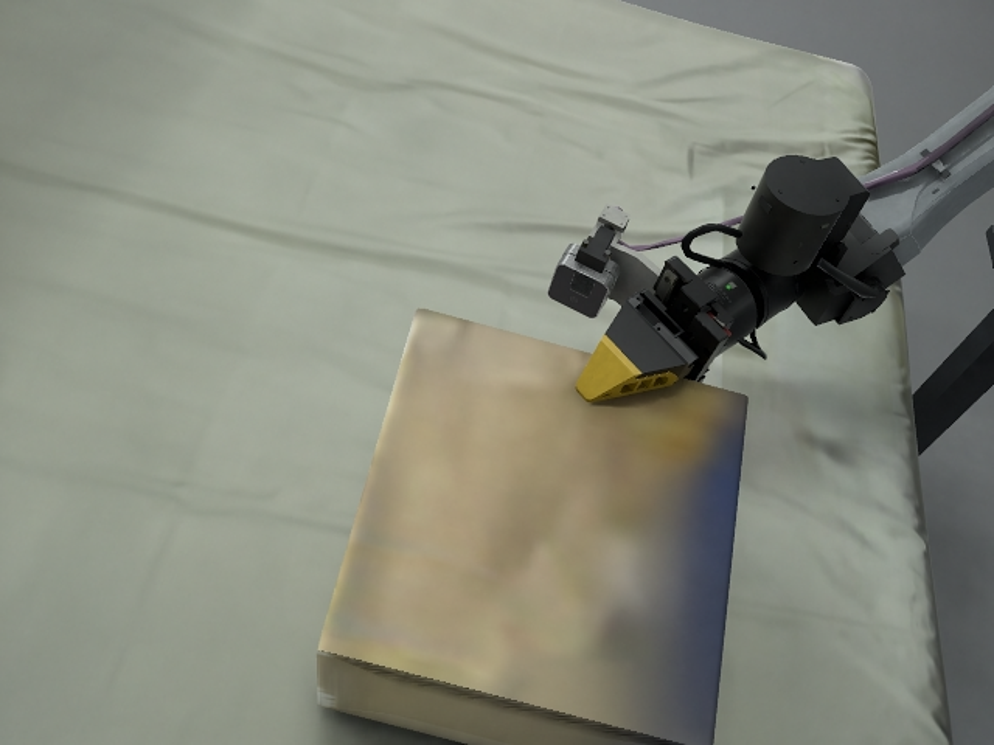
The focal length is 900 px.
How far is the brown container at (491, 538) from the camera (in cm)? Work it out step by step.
True size ≈ 22.4 cm
Edges: (358, 503), (728, 602)
Size in the image = √((728 - 358)² + (602 - 503)²) = 383 px
Depth = focal length · true size / size in the image = 900 · 22.4 / 383 = 52.6 cm
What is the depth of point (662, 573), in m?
0.532
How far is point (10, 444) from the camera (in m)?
0.674
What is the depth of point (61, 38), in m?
0.958
